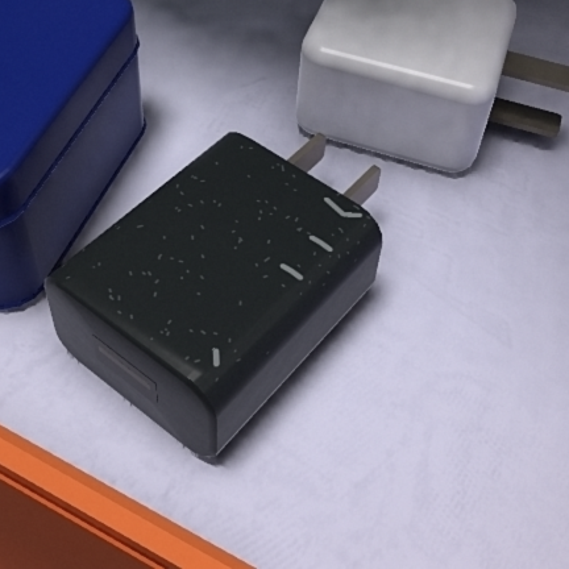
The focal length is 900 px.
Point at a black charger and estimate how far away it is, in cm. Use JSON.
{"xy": [174, 319], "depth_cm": 12.7}
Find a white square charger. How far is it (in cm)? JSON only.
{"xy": [423, 74], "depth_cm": 16.4}
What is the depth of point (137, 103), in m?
0.17
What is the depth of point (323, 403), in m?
0.14
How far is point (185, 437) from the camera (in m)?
0.13
